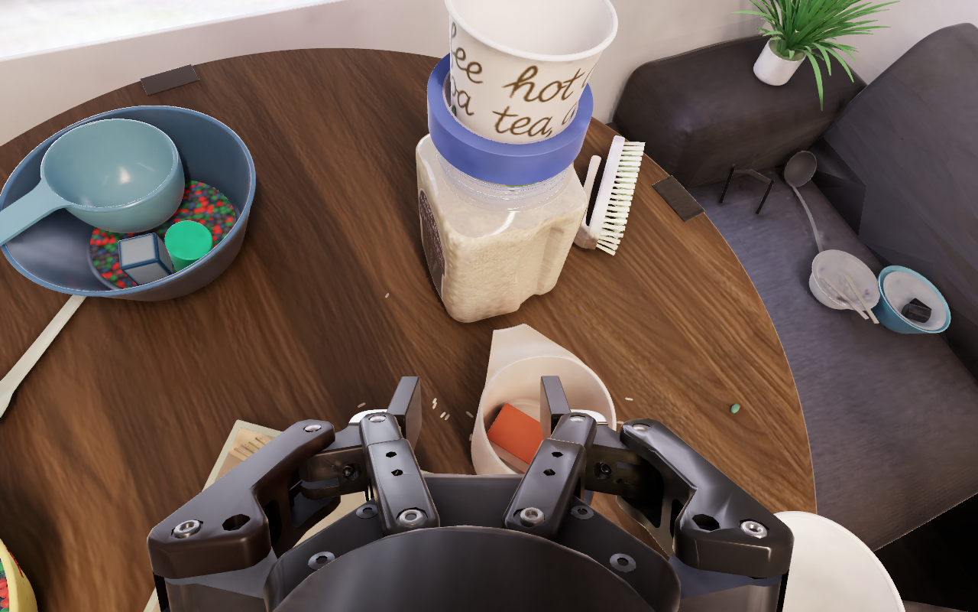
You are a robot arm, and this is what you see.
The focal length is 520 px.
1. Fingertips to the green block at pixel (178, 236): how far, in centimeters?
Approximately 27.4 centimetres
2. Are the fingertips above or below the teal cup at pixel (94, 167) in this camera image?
Below
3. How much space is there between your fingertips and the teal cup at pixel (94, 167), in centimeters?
Approximately 41.1 centimetres
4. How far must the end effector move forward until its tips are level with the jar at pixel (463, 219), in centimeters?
Approximately 13.3 centimetres
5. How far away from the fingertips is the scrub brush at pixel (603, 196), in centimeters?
Approximately 30.2 centimetres
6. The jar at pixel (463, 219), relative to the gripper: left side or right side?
Left
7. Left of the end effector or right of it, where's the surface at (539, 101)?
Right
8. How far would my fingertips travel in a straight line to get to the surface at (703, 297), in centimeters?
Approximately 31.9 centimetres
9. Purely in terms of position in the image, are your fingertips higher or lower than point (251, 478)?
Higher
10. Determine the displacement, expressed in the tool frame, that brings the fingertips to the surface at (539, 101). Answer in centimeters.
2.9 centimetres to the right, then 12.4 centimetres up, then 8.3 centimetres forward
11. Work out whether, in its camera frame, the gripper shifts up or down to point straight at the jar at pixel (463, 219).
Up
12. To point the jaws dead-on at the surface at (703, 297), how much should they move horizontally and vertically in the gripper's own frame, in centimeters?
19.4 centimetres to the right, then 1.7 centimetres down
